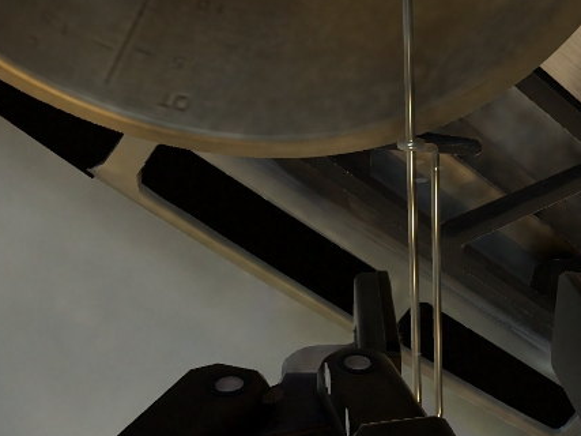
the spot at pixel <189, 338> distance from lens: 16.0in.
the spot at pixel <562, 289> compared to the spot at pixel <558, 414>, nearer: The spot at pixel <562, 289>.
depth at the spot at pixel <452, 170>: 16.4in.
